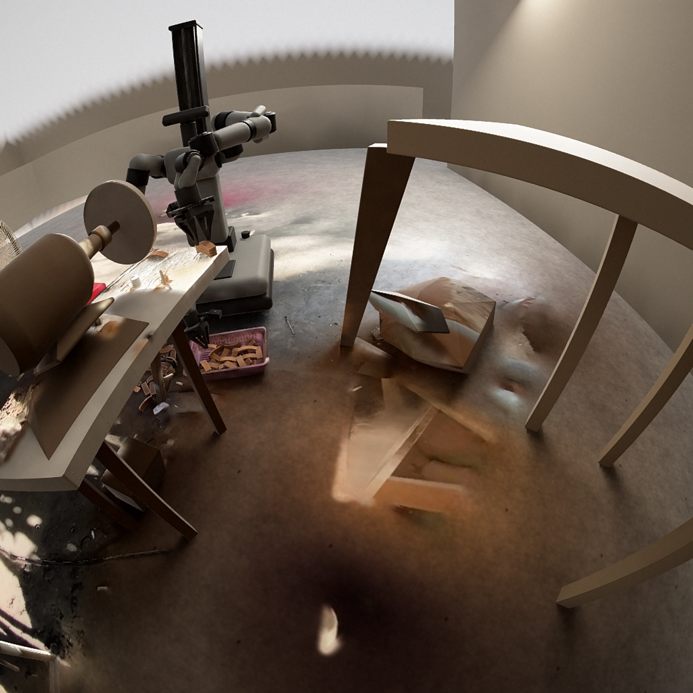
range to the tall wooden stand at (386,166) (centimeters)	30.3
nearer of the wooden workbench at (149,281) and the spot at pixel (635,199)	spot at pixel (635,199)
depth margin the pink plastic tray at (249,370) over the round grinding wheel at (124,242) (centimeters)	50.1
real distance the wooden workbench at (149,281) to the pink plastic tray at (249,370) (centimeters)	48.3
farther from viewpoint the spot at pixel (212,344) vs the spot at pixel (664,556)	spot at pixel (212,344)
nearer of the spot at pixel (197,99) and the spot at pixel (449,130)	spot at pixel (449,130)
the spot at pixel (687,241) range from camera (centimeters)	13.6
